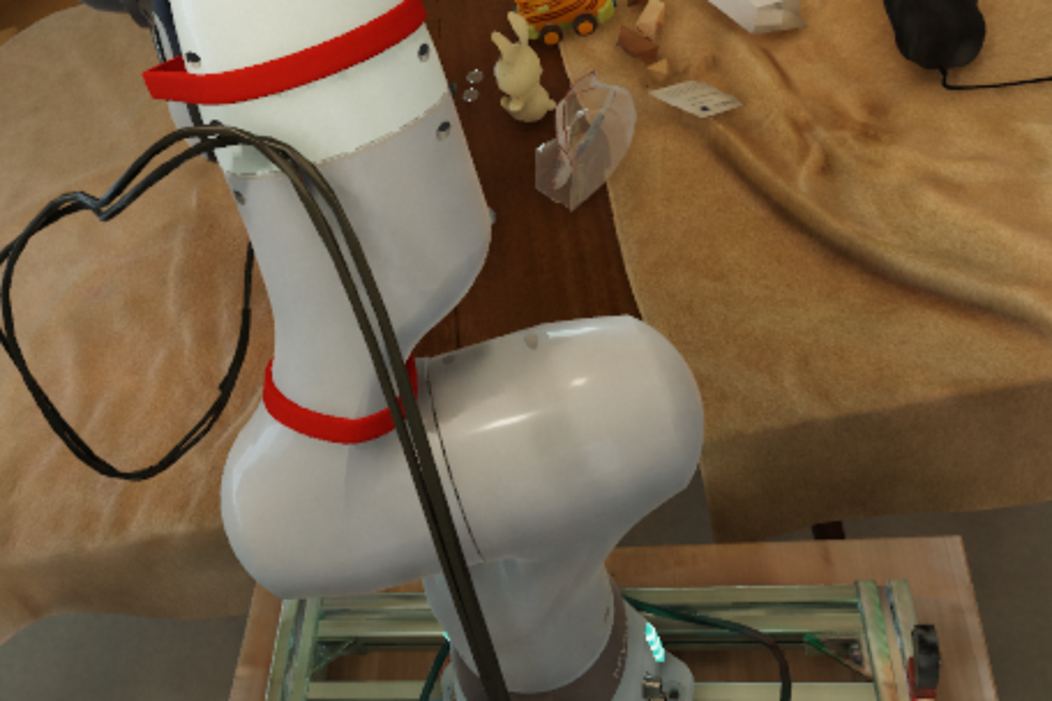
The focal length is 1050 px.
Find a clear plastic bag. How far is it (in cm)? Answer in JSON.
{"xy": [587, 155], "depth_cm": 108.4}
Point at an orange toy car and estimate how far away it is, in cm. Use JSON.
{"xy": [596, 1], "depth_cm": 127.7}
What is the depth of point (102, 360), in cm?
116.4
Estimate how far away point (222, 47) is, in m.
0.42
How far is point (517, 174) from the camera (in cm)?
117.7
